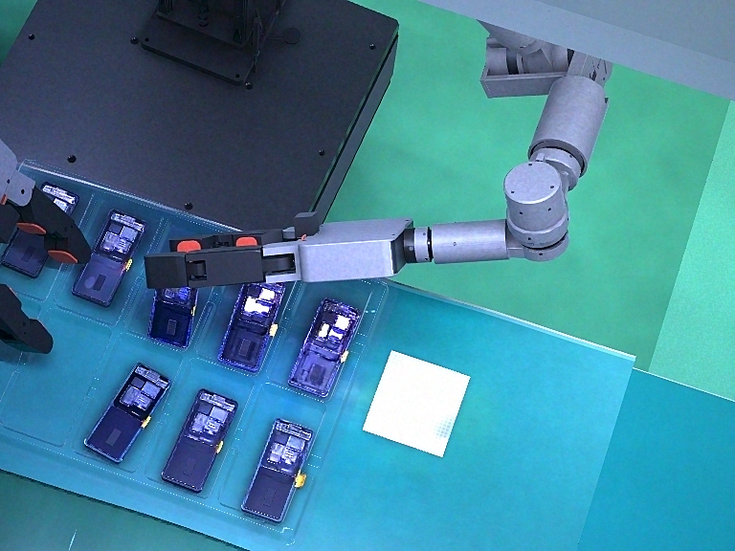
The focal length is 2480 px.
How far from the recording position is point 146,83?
3.691 meters

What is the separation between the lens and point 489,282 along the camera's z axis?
4.037 metres

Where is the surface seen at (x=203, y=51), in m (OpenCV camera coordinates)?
(-0.245, -0.336, 3.703)

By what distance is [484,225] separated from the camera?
113.61 inches

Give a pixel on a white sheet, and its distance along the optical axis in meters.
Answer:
[417, 393], 3.071 meters

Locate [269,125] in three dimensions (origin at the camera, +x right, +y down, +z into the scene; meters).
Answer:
(-0.146, -0.222, 3.674)

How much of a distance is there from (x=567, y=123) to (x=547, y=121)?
25 mm

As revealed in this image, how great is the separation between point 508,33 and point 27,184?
60.1 centimetres

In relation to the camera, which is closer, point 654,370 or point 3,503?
point 3,503

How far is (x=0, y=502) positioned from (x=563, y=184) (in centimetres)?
77.8

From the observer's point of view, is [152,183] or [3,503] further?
[152,183]

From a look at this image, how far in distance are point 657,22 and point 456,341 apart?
125.0 centimetres

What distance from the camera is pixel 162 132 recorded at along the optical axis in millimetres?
3658

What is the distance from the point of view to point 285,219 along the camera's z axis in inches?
142.18

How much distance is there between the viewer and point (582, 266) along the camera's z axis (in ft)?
13.322

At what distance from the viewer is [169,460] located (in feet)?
9.861

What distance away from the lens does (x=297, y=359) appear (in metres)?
3.069

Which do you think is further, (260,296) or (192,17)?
(192,17)
